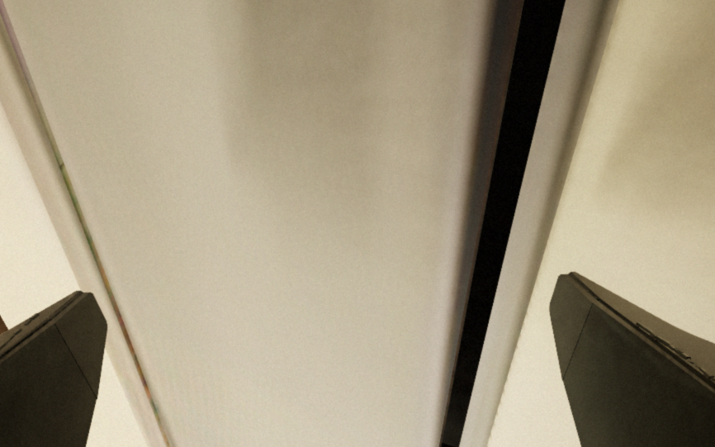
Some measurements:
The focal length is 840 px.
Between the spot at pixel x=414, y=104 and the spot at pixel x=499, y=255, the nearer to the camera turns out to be the spot at pixel x=414, y=104.
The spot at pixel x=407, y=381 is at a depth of 236mm.
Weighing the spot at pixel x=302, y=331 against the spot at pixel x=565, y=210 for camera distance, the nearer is the spot at pixel x=565, y=210.
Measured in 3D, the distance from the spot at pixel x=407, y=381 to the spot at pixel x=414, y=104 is 103mm.
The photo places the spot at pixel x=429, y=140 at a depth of 164mm.
